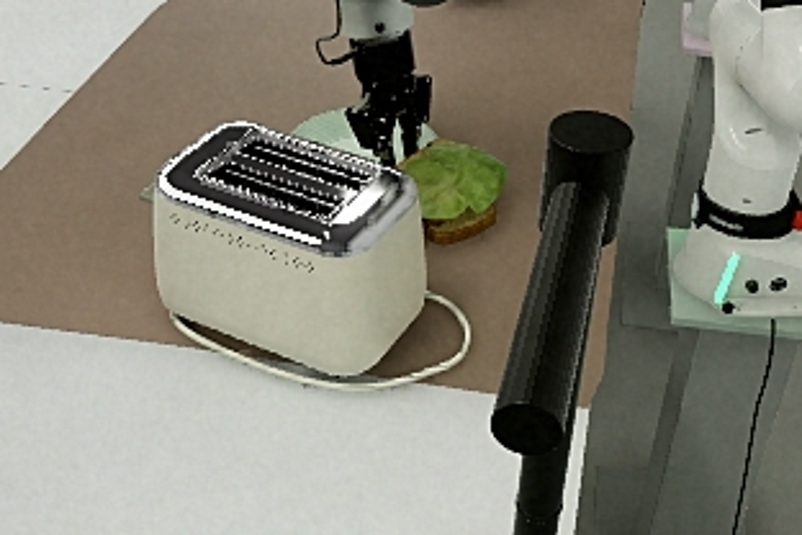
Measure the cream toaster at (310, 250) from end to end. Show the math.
Real size: about 29.9 cm
Opposite edges: (146, 189), (423, 293)
Size in the image = sqrt((423 - 146)^2 + (293 - 189)^2) = 296 px
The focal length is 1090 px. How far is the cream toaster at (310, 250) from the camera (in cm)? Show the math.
Distance = focal length * real size / size in the image = 1090 * 29.9 / 296 = 110.1 cm
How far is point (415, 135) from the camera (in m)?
1.377
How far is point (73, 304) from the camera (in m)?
1.185
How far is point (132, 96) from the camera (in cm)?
154.9
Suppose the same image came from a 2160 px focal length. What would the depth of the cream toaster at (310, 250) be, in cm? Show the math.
Distance = focal length * real size / size in the image = 2160 * 29.9 / 296 = 218.2 cm
